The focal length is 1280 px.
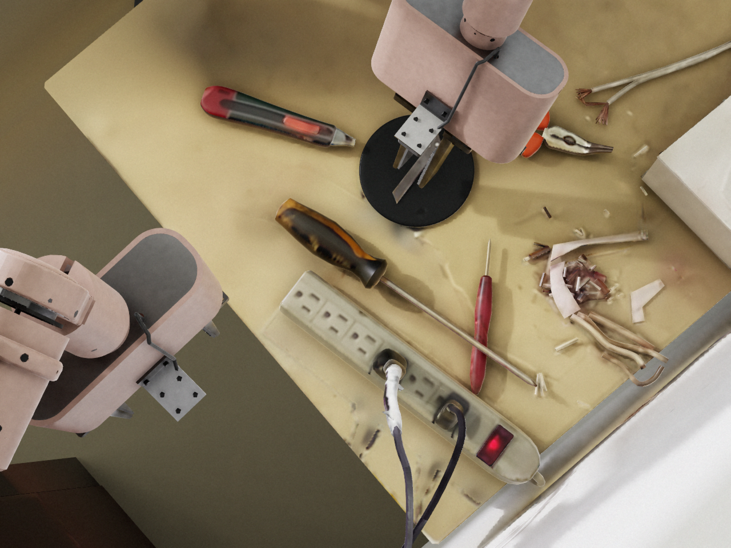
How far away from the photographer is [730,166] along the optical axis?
1.07m

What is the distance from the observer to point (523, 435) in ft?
3.69

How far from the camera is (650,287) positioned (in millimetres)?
1169

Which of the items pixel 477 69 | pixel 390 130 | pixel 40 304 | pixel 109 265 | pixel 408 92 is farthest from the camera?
pixel 390 130

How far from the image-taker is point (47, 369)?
0.64 metres

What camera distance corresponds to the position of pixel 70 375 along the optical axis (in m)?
0.80

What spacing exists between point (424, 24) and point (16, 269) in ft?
1.49

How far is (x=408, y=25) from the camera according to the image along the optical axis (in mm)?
995

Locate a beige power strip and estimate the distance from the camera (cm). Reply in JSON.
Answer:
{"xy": [423, 399], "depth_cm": 112.6}

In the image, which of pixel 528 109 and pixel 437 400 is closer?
pixel 528 109

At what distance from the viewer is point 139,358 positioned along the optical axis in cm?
82.3

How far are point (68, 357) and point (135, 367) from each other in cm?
5.0

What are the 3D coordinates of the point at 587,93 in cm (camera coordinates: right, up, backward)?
(20.8, 16.9, -119.6)

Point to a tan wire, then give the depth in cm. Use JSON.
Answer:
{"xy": [584, 318], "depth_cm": 116.1}

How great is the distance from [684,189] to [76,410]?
0.56 meters

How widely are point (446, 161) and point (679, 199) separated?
8.45 inches

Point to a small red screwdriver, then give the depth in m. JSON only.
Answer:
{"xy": [481, 329], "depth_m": 1.155}

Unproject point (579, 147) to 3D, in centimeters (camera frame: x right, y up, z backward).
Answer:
(19.8, 11.7, -118.2)

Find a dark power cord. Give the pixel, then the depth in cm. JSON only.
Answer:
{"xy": [409, 535], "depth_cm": 103.7}

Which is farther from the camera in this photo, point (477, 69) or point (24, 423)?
point (477, 69)

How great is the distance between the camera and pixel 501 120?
39.53 inches
